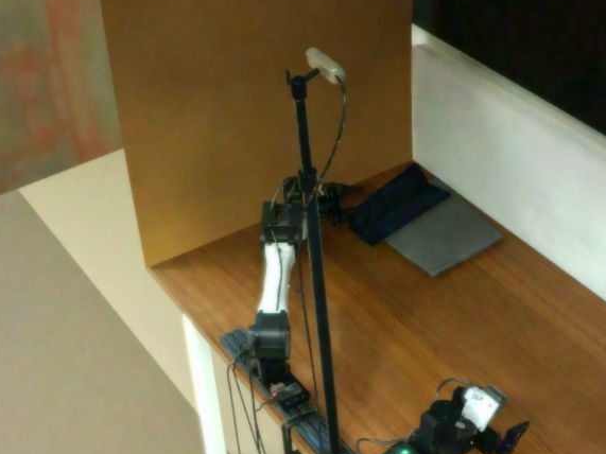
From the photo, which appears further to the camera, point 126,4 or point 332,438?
point 126,4

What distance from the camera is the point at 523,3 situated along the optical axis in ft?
8.624

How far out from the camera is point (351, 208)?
3002 mm

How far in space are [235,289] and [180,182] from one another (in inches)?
11.55

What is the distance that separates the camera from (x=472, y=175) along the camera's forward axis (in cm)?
300.5

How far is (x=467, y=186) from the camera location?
304.6 centimetres

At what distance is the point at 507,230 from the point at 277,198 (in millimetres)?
593

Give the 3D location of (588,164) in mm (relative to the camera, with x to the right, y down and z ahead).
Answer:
(624, -136, 2584)

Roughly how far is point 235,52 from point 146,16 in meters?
0.268

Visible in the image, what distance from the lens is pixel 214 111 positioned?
9.170 ft

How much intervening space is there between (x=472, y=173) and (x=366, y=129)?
30.5 centimetres

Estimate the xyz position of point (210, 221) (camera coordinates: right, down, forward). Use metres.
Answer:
(-0.236, -0.015, 2.963)

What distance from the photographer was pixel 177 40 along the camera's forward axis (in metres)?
2.627

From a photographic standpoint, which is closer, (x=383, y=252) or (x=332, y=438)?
(x=332, y=438)

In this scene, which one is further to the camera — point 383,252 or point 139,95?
point 383,252

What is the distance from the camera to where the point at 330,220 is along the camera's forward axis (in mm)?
2982

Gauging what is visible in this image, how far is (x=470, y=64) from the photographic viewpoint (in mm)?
2880

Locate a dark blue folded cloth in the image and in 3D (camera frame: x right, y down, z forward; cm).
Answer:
(403,192), at (26.2, -9.0, 304.4)

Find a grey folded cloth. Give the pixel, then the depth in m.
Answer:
[450, 228], 2.952 m
